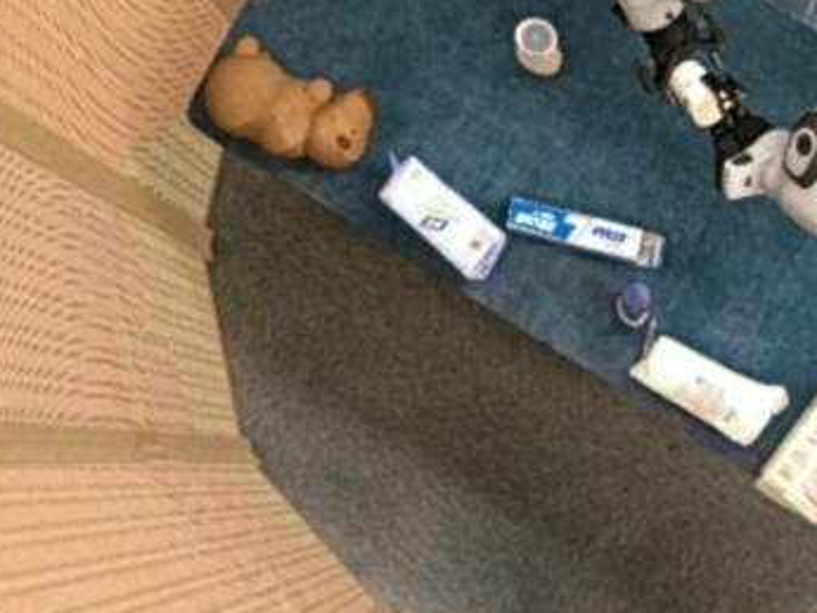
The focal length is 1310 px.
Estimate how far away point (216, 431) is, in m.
2.829
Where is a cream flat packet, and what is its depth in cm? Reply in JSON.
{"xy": [711, 384], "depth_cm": 225.1}
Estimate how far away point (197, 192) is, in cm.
293.7
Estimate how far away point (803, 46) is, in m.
2.279
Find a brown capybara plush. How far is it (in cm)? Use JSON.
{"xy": [254, 107], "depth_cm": 218.4}
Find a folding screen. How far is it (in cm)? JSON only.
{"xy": [24, 434], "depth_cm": 182.9}
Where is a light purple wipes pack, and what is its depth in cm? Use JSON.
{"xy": [444, 216], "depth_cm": 218.8}
